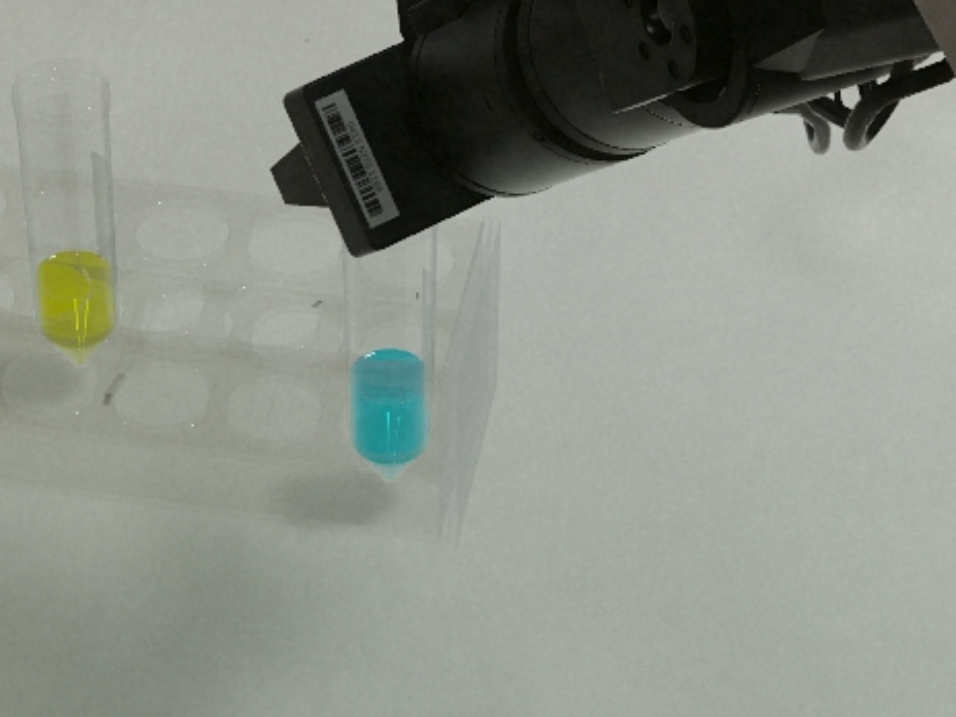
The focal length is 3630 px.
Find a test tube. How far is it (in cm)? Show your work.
Position in the image: (48, 124)
Opposite edges: (59, 58), (64, 240)
Size in the image = √((64 - 59)² + (240 - 58)²) = 182 px
Physical size ≈ 5.9 cm
Depth = focal length · physical size / size in the image = 3630 · 5.9 / 182 = 117.7 cm
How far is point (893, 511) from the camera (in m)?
1.182
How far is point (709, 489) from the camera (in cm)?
118.7
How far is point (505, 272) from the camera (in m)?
1.268
